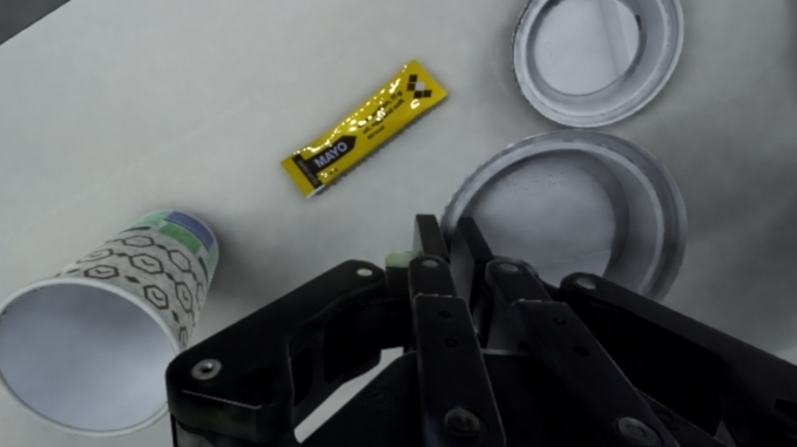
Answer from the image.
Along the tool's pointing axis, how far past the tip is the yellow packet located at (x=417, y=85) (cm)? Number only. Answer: 12.8
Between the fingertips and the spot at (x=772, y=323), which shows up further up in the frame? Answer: the fingertips
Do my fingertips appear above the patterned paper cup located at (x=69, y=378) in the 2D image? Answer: yes
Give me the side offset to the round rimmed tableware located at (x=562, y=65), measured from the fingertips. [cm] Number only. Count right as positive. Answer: 8.7
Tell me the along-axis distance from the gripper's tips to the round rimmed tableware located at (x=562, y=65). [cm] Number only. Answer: 12.7
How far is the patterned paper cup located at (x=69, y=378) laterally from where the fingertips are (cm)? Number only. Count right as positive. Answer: -18.6
